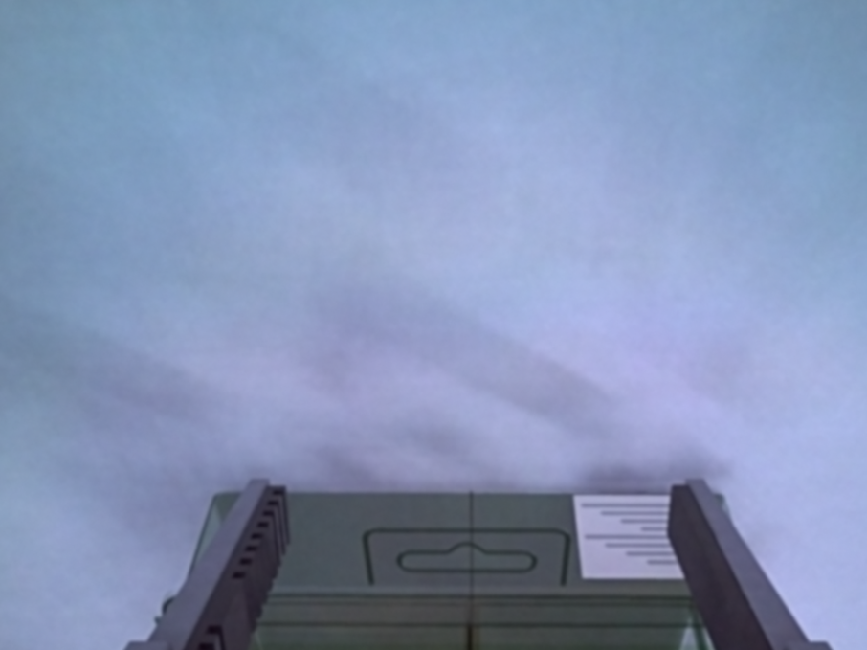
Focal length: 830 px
- forward reach from the gripper tips to the spot at pixel (510,348) (centimeters): 2
- forward reach from the gripper tips to the spot at pixel (386,344) (centimeters): 2
- gripper lateral delta to the spot at pixel (239,216) (centimeters): 4 to the left
- planar gripper move to the spot at pixel (386,344) (centimeters): 2 to the left; 3 up
- Fingers up or down in cam image for the spot at pixel (239,216): up
